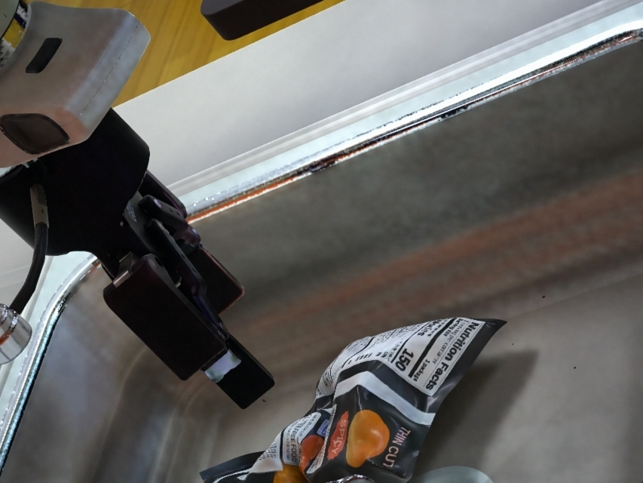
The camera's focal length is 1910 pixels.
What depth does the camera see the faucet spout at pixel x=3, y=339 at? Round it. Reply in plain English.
Roughly 72 cm from the viewpoint.
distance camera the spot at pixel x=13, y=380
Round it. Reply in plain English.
Roughly 107 cm.
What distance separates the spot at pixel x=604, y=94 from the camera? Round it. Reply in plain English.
I'd say 96 cm.
